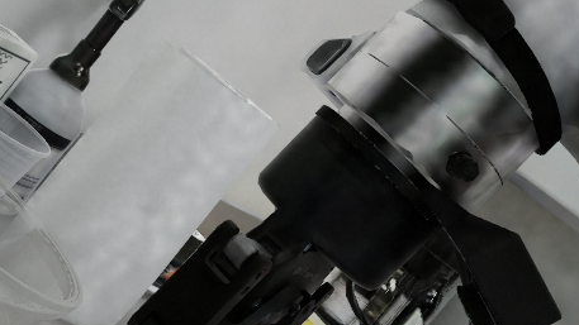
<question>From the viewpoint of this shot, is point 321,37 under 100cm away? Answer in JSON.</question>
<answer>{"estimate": false}</answer>
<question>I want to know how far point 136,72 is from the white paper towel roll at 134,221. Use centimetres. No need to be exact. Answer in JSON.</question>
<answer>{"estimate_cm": 14}</answer>
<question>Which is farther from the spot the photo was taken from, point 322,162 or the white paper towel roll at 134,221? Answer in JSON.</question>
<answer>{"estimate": "white paper towel roll at 134,221"}</answer>
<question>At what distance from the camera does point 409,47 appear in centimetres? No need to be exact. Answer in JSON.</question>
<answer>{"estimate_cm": 37}</answer>
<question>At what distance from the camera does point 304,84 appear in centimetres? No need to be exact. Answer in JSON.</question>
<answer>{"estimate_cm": 156}</answer>
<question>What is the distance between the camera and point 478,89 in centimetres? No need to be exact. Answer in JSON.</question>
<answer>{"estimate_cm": 36}</answer>
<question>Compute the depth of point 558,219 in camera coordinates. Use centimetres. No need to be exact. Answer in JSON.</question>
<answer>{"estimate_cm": 207}</answer>
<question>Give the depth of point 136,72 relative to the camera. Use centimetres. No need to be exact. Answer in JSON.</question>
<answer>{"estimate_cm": 82}</answer>
